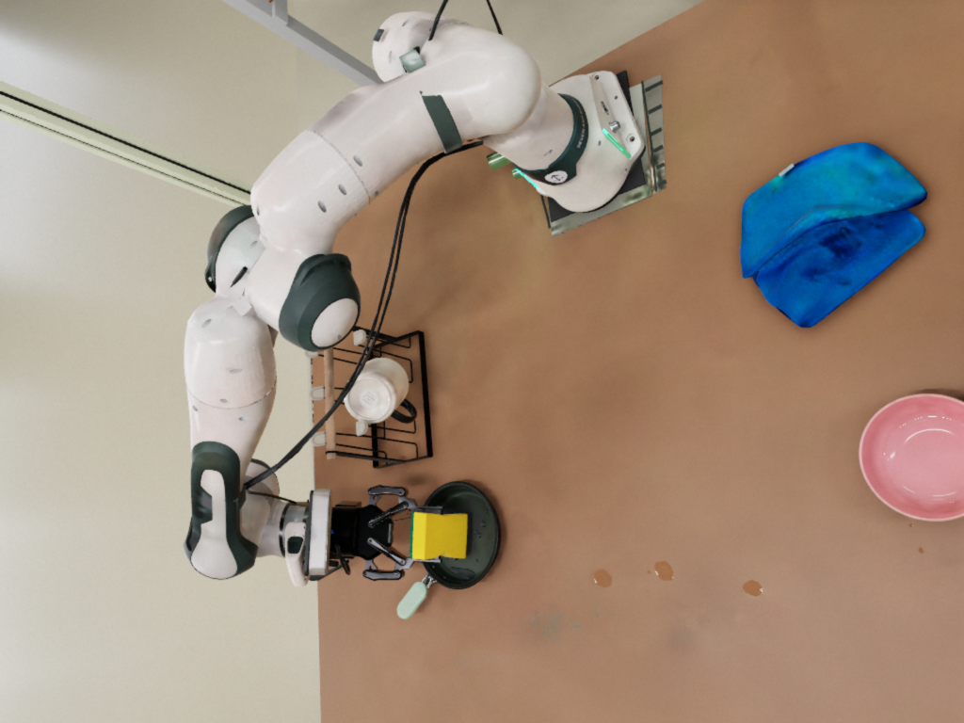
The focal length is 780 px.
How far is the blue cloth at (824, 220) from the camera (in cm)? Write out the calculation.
True span ≈ 18.6 cm
Edge pixels: (784, 169), (871, 280)
Span in pixels = √((871 - 784)² + (280 - 169)²) = 141 px
Distance = focal length × true span / span in pixels = 780 × 18.6 / 141 = 102.9 cm
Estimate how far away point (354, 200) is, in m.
0.876
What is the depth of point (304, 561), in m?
1.125
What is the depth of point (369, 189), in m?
0.882
